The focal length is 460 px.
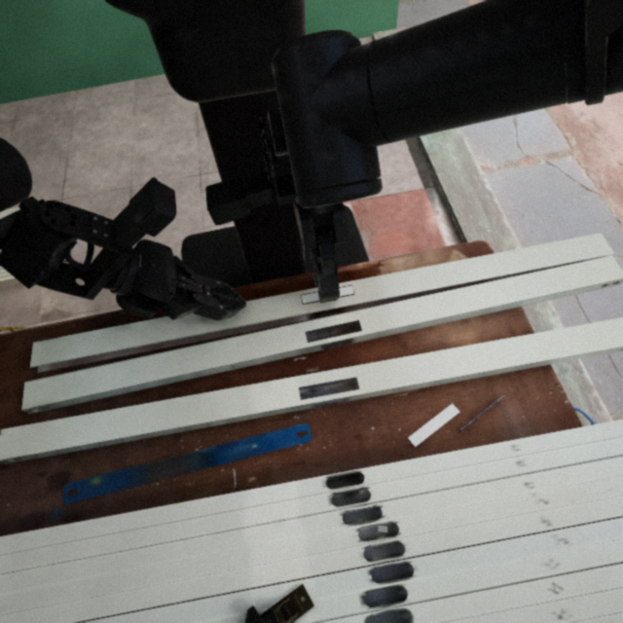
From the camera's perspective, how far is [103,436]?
0.577 m

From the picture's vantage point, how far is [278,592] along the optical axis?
46.5cm

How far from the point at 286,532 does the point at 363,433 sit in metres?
0.152

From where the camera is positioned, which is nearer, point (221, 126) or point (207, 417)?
point (207, 417)

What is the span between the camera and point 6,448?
1.890ft

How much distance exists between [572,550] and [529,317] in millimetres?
1156

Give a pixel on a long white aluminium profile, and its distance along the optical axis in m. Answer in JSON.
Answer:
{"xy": [476, 557], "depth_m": 0.470}

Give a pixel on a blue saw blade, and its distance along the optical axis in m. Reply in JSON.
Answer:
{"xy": [159, 472], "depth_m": 0.567}

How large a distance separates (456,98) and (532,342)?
0.402m

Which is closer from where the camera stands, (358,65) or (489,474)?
(358,65)

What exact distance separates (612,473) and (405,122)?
443 mm

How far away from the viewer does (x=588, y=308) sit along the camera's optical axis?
186.5cm

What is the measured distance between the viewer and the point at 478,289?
65.2 centimetres

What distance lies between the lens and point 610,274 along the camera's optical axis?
652 millimetres

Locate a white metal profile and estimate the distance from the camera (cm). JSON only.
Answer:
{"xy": [377, 324], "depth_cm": 63.3}

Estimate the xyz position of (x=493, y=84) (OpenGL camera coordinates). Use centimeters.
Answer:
(11.7, 14.6, -29.4)

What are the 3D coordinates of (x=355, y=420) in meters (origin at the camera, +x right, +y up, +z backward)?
(0.057, -0.139, -0.589)

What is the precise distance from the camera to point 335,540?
48.5 centimetres

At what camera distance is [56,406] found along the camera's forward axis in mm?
613

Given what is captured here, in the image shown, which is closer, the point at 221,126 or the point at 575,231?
the point at 221,126
